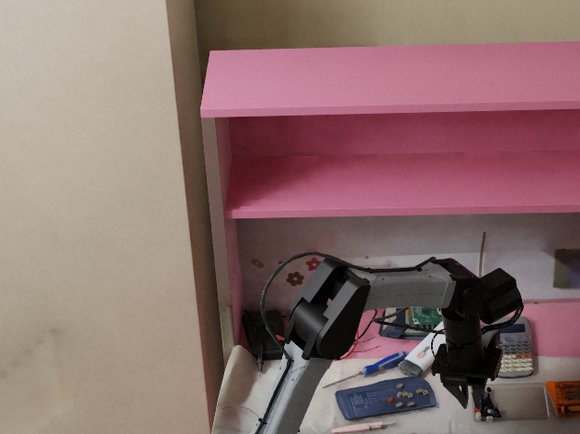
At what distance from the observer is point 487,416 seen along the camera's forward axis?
10.315 feet

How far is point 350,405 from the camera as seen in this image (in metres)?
3.188

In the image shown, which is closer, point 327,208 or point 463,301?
point 463,301

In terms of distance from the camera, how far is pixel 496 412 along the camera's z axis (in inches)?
123.60

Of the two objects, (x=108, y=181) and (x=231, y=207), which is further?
(x=108, y=181)

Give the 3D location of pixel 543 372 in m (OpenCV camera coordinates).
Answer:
(0.429, 0.262, 3.237)

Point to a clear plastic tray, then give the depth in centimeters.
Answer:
(529,406), 316.0 centimeters

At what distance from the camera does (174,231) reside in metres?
3.424

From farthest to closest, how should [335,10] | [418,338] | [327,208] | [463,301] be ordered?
[335,10], [418,338], [327,208], [463,301]

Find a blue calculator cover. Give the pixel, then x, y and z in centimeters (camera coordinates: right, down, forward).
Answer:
[372,406], at (13.8, 31.5, 318.3)

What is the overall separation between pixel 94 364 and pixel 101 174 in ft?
1.411

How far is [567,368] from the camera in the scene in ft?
10.637

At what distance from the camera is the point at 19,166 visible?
3362 mm

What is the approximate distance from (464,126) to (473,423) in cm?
49.6

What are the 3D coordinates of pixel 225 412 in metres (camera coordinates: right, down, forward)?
(-0.107, 0.325, 3.170)

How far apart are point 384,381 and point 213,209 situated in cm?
42.0

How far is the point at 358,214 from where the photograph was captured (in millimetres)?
3119

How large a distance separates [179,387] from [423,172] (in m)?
0.730

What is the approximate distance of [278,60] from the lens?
3127 mm
